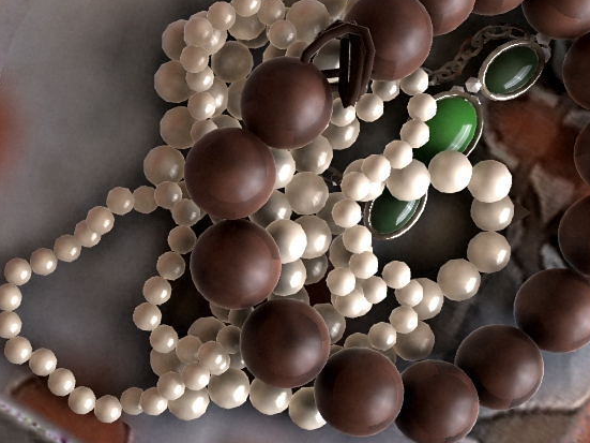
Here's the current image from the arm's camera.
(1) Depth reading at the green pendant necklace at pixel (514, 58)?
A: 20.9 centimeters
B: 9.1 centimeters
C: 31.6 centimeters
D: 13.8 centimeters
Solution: A: 20.9 centimeters
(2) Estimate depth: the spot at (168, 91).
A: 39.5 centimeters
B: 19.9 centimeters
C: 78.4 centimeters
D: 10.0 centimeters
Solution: B: 19.9 centimeters
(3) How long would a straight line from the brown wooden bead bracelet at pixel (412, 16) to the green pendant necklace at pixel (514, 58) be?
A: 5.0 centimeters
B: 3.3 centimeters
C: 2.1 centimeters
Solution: B: 3.3 centimeters
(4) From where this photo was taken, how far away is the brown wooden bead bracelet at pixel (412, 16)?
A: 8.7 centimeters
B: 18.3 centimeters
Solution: B: 18.3 centimeters
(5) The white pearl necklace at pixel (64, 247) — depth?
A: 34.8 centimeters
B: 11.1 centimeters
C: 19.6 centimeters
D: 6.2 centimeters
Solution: C: 19.6 centimeters
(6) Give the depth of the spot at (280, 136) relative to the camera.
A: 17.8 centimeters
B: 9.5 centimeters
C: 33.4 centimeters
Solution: A: 17.8 centimeters
